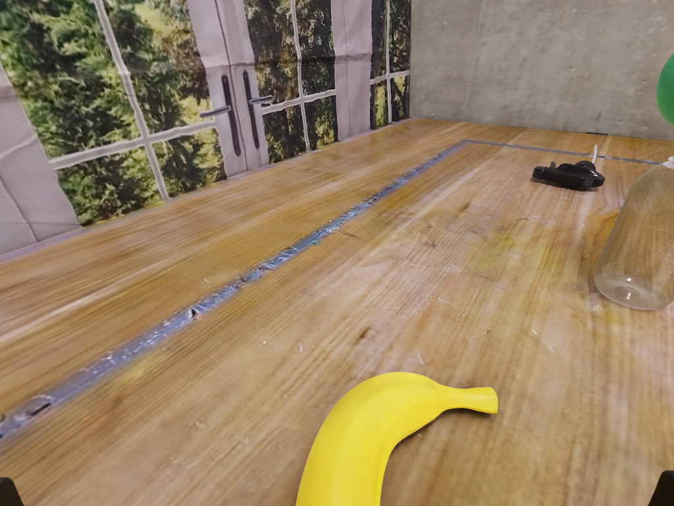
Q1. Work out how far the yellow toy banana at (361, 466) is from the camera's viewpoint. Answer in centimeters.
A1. 15.6 cm

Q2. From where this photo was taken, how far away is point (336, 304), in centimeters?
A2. 30.5 cm

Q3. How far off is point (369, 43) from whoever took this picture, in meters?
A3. 0.832 m

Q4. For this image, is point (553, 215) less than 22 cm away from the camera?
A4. no

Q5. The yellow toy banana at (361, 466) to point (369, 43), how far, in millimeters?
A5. 906 mm

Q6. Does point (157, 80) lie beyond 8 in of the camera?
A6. yes

